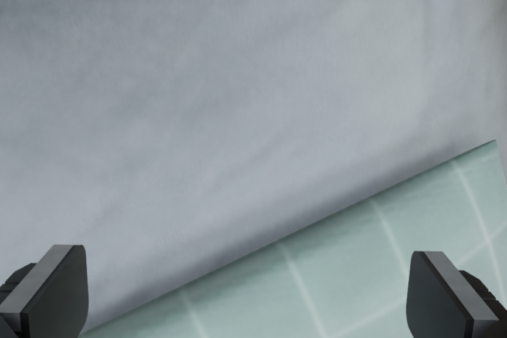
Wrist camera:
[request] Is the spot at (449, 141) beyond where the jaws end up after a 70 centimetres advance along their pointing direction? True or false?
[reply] False.
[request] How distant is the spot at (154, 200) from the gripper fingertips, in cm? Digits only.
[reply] 29.1
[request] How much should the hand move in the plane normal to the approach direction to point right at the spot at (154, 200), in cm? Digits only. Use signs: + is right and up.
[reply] -7.6, -6.9
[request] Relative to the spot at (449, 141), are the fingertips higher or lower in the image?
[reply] Lower.
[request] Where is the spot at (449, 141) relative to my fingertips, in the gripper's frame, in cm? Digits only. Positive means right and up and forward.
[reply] 18.0, -3.9, 34.6
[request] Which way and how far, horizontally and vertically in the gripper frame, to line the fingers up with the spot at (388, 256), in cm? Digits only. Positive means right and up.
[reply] 10.6, -10.9
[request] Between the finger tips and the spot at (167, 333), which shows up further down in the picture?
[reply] The spot at (167, 333).
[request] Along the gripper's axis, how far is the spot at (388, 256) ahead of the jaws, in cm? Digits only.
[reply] 25.2
